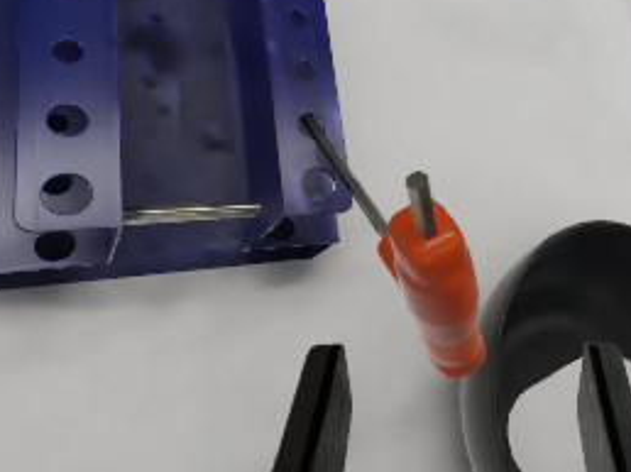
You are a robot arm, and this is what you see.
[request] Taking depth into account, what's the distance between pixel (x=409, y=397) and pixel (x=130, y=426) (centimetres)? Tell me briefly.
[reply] Best guess: 11.3 centimeters.
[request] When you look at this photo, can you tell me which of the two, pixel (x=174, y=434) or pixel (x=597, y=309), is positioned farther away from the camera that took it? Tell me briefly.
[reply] That's pixel (x=597, y=309).
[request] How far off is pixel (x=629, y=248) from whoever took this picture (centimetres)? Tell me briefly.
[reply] Looks like 28.8 centimeters.
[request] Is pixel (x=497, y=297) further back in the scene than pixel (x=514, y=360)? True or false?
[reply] false
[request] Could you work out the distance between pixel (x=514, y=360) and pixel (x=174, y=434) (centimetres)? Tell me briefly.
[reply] About 16.1 centimeters.
